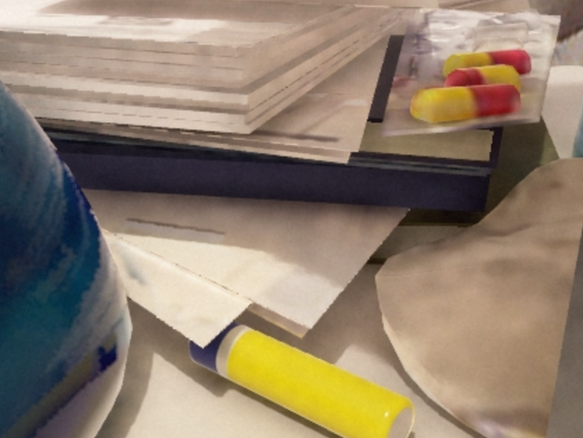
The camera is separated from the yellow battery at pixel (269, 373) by 14.2 cm.
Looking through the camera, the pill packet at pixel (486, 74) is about 18.3 cm away.
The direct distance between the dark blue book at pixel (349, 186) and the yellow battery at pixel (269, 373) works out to 6.3 cm.
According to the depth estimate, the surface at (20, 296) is 11.1 cm from the camera.
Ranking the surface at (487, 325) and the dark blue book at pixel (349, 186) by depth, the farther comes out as the dark blue book at pixel (349, 186).
